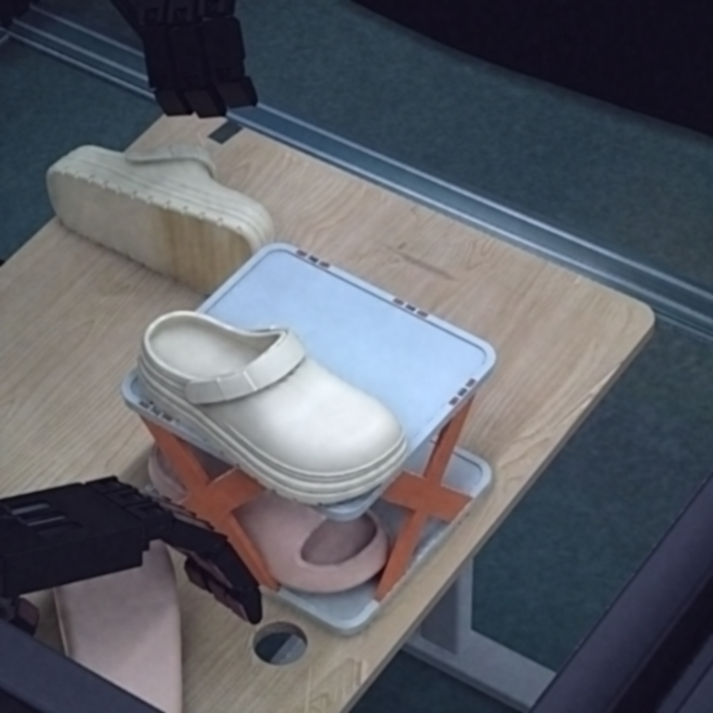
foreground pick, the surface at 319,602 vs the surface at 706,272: The surface at 319,602.
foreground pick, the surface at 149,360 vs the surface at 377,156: The surface at 149,360.
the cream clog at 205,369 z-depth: 2.30m.
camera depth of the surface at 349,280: 2.42m.
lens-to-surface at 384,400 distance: 2.32m.
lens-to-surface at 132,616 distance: 2.27m.
